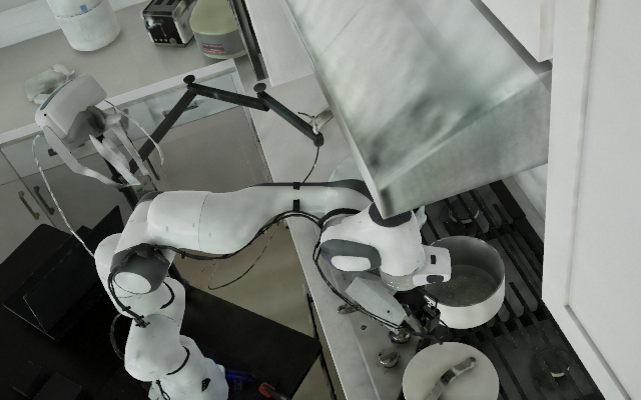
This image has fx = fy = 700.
<question>Distance of the surface at 174,286 from the lens? Answer in a sentence.</question>
<answer>Judging by eye, the surface at 174,286 is 1.62 m from the camera.</answer>
<question>Distance of the laptop at 51,297 from the lens? Answer in a sentence.</question>
<answer>Judging by eye, the laptop at 51,297 is 1.96 m from the camera.</answer>
<question>Distance of the hob grate at 522,318 from the lens? Answer in a sentence.</question>
<answer>Judging by eye, the hob grate at 522,318 is 1.61 m from the camera.</answer>
